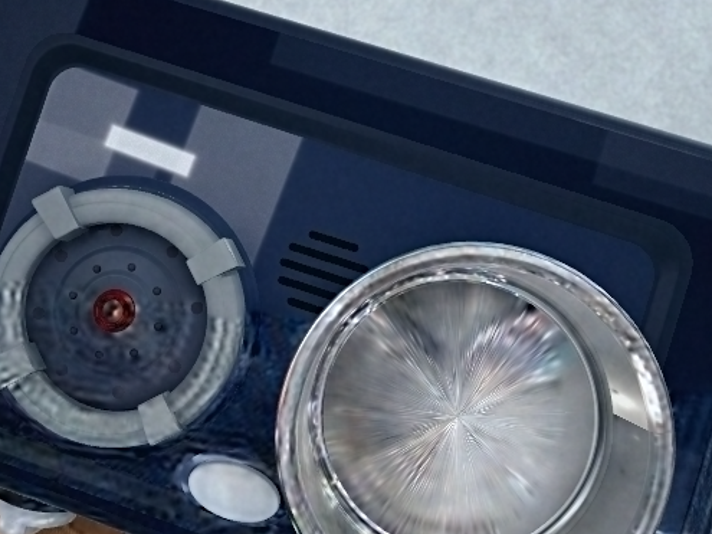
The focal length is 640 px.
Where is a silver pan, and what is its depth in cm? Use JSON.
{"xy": [456, 436], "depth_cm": 19.0}
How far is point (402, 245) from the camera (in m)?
0.206
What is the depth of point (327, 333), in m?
0.164
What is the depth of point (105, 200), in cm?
20.3
